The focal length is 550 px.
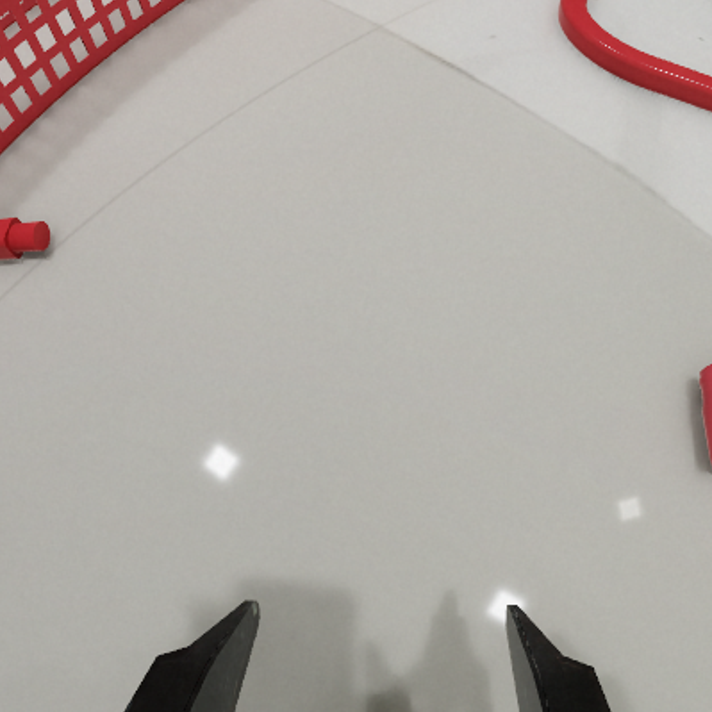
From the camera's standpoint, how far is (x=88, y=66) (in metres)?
0.33

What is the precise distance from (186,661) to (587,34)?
364 millimetres

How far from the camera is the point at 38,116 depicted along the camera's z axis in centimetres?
31.6

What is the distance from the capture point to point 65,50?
30.2 cm

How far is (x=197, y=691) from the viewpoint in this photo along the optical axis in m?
0.09

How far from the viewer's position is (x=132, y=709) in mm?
82

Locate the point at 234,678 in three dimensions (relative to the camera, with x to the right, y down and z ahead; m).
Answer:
(-0.029, 0.073, 0.108)

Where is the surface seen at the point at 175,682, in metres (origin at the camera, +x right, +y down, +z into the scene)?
(-0.037, 0.063, 0.091)

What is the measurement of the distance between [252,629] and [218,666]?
0.03 metres

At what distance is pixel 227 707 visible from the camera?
0.332ft

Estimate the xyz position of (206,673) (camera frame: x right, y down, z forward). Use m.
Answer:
(-0.031, 0.062, 0.094)

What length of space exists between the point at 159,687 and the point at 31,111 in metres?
0.37

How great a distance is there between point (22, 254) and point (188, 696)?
26.7 cm

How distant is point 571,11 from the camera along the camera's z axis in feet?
0.95

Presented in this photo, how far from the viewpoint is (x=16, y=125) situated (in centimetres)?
30.4

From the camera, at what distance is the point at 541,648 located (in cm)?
9.9
